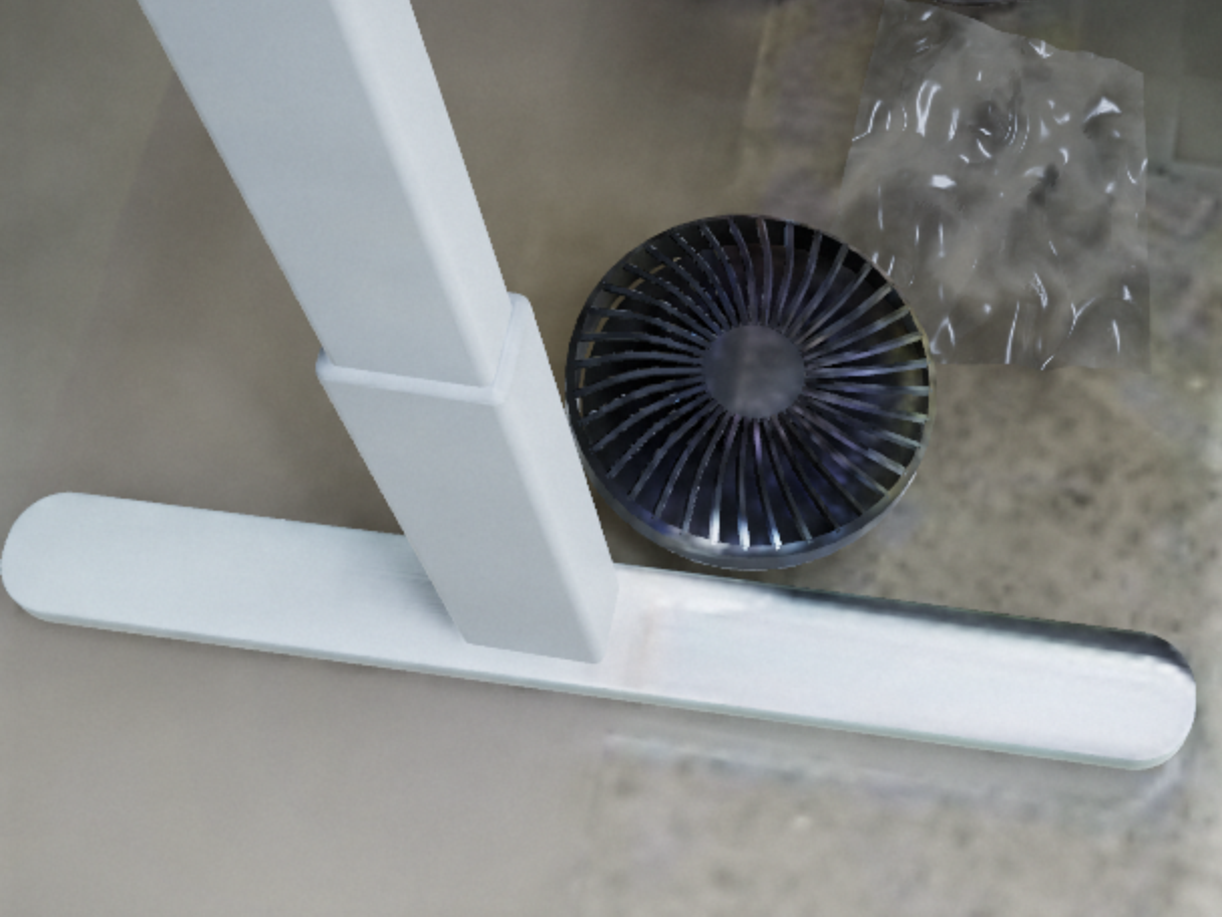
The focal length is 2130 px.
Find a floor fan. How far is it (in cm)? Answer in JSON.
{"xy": [692, 379], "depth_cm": 117.0}
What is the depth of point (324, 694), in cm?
119.8
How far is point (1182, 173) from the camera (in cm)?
132.0
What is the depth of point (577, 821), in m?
1.16
